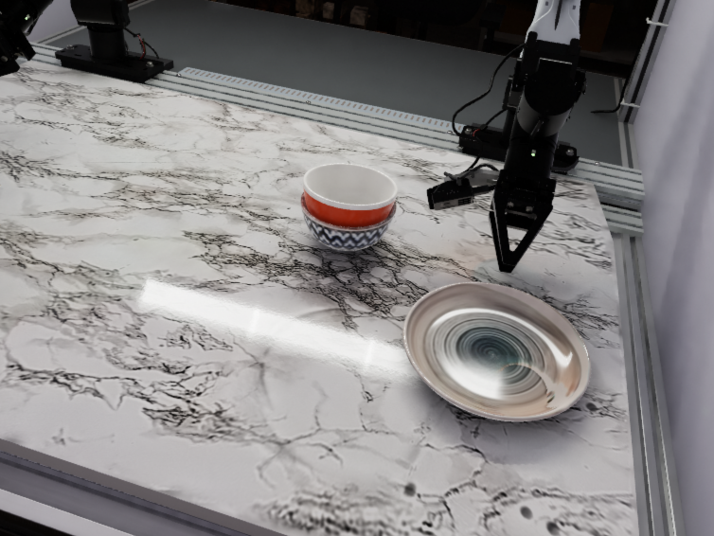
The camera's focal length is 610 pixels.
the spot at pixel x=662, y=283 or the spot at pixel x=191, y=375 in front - the spot at pixel x=191, y=375
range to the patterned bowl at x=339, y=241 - 0.73 meters
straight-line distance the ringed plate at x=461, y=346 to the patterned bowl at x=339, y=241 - 0.19 meters
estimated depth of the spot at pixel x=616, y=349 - 0.67 meters
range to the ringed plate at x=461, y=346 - 0.65 meters
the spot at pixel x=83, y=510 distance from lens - 0.52 meters
